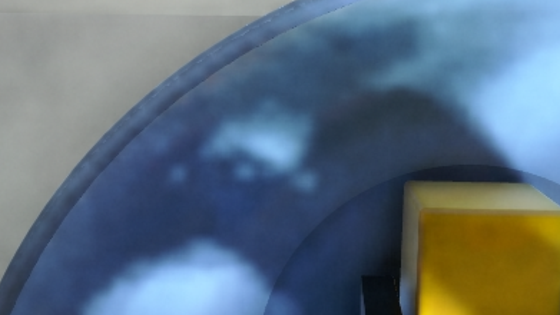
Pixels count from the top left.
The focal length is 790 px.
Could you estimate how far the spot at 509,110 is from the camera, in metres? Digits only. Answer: 0.16
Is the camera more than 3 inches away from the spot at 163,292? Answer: yes
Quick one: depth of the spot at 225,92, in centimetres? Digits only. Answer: 13
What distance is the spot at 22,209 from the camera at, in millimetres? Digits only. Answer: 176
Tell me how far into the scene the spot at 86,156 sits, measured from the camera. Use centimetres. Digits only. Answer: 10
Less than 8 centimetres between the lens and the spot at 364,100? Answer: no
